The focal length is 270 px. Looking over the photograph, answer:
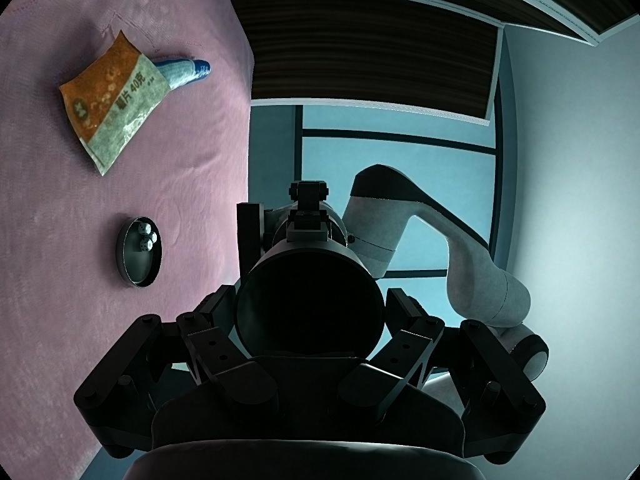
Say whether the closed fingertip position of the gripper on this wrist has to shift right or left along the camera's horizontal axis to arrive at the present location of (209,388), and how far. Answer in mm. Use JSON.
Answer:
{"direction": "left", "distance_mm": 26}

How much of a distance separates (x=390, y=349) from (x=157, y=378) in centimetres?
9.0

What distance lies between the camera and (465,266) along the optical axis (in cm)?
38.6

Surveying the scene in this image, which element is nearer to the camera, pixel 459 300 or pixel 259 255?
pixel 259 255

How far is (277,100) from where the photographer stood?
968 mm

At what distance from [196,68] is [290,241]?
14.02 inches

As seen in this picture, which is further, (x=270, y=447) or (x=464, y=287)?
(x=464, y=287)

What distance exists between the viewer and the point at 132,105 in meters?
0.19

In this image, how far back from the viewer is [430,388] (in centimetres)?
45.1

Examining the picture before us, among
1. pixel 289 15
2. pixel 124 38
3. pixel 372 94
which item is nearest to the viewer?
pixel 124 38

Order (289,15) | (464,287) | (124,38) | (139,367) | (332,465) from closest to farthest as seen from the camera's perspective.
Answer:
(332,465), (139,367), (124,38), (464,287), (289,15)

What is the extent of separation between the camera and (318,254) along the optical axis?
0.19m

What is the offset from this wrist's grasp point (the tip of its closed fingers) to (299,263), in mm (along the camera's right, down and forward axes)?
(-9, -18, 34)

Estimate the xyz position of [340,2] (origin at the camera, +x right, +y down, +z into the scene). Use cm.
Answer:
(7.8, -89.1, 73.0)

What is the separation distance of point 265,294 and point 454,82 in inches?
46.67

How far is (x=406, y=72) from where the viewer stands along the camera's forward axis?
902mm

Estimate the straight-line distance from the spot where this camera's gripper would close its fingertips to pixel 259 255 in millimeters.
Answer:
147

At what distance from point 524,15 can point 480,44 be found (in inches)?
13.91

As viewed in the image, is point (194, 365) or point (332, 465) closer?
point (332, 465)

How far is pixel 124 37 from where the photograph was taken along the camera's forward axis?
0.16m

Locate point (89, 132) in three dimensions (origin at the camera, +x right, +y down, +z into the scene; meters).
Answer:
(-0.198, -0.093, 0.158)

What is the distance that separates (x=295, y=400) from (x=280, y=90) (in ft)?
3.61

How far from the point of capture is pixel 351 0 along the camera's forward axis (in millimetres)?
727

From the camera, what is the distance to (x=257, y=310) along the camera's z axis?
0.520 ft

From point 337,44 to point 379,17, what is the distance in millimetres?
207

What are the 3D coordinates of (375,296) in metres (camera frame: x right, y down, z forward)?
(0.028, 0.029, 0.134)

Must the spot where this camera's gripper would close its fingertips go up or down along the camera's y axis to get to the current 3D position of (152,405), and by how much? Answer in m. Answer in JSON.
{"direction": "down", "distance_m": 0.018}
